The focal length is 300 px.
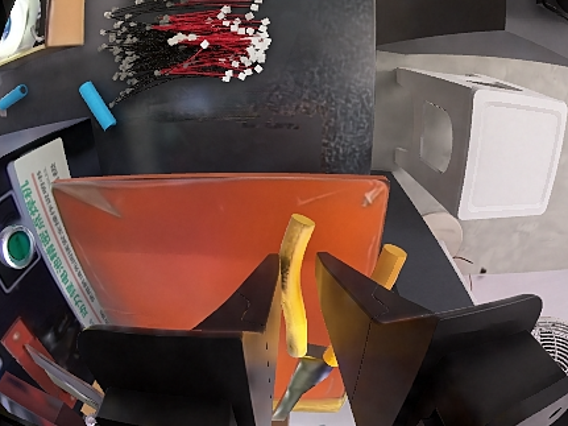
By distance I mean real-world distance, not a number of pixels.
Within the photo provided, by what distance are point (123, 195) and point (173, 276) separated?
0.059 meters

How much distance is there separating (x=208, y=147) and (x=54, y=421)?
0.783 feet

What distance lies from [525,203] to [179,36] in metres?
0.740

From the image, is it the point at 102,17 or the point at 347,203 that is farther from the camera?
the point at 102,17

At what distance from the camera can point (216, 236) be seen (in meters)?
0.156

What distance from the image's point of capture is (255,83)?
0.220 m

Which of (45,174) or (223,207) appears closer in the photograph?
(223,207)

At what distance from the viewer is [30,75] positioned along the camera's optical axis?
0.696 ft

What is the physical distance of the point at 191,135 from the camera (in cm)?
24.4

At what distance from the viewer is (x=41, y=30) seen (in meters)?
0.176

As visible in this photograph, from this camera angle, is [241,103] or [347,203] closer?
[347,203]

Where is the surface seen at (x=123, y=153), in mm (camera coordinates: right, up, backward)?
(-156, 58, -255)

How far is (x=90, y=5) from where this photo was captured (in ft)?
0.600

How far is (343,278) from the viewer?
3.28 inches

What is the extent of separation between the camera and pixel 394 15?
0.469 metres

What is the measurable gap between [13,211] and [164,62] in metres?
0.167

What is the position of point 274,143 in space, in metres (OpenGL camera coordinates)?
(-0.008, 0.059, -0.244)
